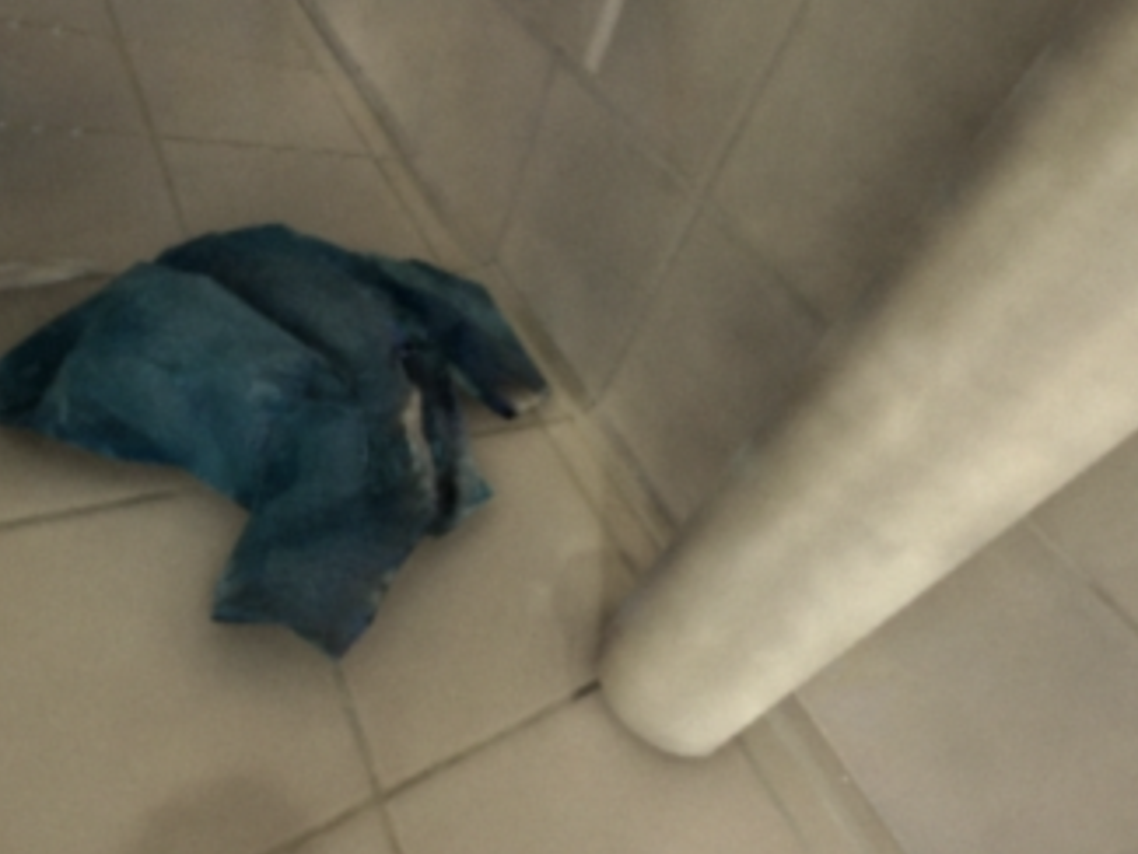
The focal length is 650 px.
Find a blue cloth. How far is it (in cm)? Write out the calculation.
Location: (176, 341)
Endpoints: (139, 263), (437, 536)
Span in the image = √((437 - 139)² + (536 - 263)²) = 404 px
Physical span ≈ 13.3 cm
Distance from the camera = focal length · physical span / span in the image = 650 · 13.3 / 404 = 21.4 cm
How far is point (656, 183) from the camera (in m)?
0.257
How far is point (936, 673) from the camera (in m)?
0.196
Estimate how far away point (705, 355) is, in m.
0.250
